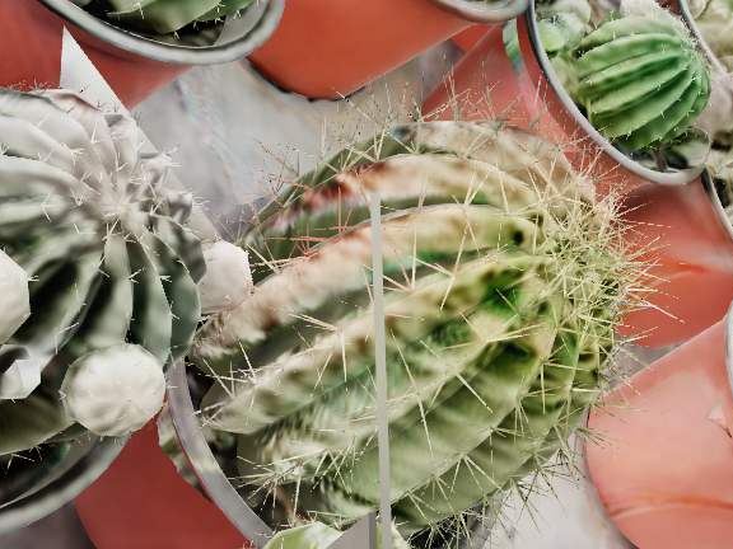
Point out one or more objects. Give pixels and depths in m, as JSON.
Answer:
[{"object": "label", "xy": [378, 351], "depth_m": 0.100}, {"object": "potted cactus", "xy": [272, 436], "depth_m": 0.264}]

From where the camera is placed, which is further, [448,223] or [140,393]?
[448,223]

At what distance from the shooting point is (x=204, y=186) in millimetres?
426

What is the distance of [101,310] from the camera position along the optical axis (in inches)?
7.98

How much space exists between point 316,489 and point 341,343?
0.169 feet

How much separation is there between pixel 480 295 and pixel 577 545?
274mm

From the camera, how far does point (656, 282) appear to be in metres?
0.53

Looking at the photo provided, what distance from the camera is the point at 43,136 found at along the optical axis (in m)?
0.20

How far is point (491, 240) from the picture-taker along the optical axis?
9.42 inches

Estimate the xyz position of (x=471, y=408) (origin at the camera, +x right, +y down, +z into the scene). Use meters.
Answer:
(0.023, 0.030, 0.241)

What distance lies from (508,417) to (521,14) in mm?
259

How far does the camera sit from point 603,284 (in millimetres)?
254

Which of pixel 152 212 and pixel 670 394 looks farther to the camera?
pixel 670 394

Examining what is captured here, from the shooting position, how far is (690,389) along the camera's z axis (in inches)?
18.03

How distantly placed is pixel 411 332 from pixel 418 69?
1.079 feet

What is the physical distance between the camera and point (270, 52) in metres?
0.46

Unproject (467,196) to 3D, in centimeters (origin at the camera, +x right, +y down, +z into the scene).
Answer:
(2.2, -1.7, 23.5)

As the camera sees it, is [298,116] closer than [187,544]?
No
